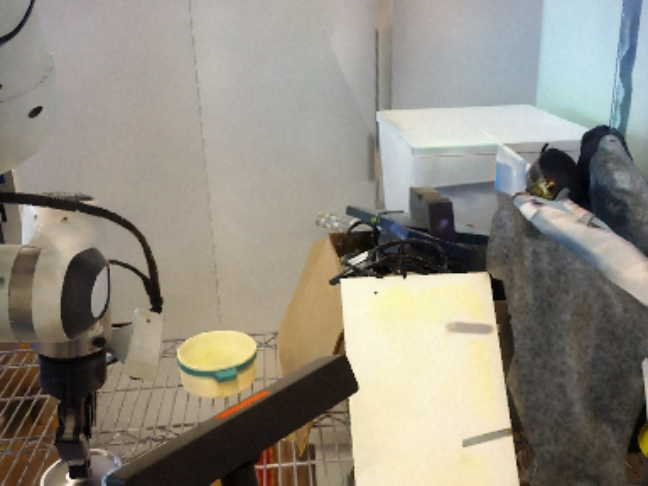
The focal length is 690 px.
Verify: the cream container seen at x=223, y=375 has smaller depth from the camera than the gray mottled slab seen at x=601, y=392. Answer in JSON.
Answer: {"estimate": false}
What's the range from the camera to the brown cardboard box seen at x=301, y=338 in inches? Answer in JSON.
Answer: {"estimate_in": 43.9}
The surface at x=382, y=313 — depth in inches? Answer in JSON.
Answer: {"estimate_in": 34.5}
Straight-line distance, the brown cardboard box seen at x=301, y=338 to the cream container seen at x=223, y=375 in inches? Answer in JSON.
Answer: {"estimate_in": 5.6}
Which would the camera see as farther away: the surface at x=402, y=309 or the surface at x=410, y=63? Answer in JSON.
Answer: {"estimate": "surface at x=410, y=63"}
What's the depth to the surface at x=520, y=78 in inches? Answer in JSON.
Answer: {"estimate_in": 68.6}
